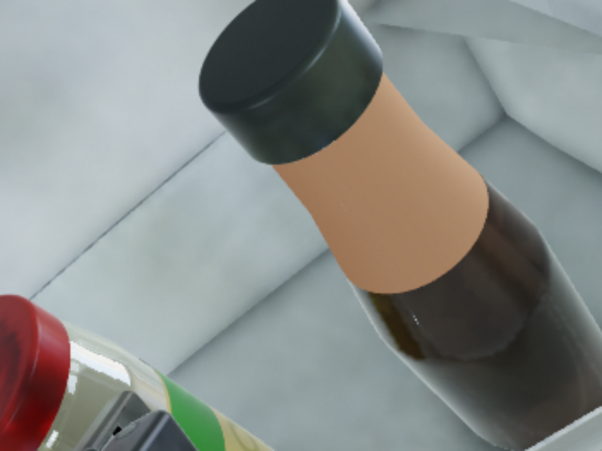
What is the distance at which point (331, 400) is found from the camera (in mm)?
336

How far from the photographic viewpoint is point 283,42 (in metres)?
0.173

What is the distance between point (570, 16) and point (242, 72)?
154 mm

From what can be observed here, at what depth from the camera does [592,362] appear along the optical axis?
0.256 m

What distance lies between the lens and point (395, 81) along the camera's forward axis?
35.2cm

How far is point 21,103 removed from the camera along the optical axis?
0.303 meters

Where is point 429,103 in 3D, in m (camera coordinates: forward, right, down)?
(0.364, 0.057, -0.054)

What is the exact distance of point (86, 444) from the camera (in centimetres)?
16.4

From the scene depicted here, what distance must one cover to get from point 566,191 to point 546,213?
12mm

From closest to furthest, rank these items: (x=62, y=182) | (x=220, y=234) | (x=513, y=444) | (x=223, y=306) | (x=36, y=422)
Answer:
(x=36, y=422) → (x=513, y=444) → (x=62, y=182) → (x=220, y=234) → (x=223, y=306)

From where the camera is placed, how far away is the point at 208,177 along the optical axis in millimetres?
348

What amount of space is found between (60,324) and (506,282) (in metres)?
0.124

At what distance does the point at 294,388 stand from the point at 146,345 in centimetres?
8.4

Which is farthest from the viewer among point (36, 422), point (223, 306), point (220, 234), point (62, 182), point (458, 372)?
point (223, 306)

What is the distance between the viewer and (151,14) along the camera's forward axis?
0.993 ft

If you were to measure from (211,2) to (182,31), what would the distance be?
16 mm

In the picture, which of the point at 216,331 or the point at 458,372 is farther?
the point at 216,331

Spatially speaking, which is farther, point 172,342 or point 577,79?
point 172,342

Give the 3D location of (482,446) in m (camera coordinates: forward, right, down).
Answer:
(0.286, 0.066, 0.080)

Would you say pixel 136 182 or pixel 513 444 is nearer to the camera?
pixel 513 444

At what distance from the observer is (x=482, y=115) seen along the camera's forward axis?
14.87 inches

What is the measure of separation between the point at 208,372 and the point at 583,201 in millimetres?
190

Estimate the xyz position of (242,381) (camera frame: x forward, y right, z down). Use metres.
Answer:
(0.372, -0.028, 0.075)
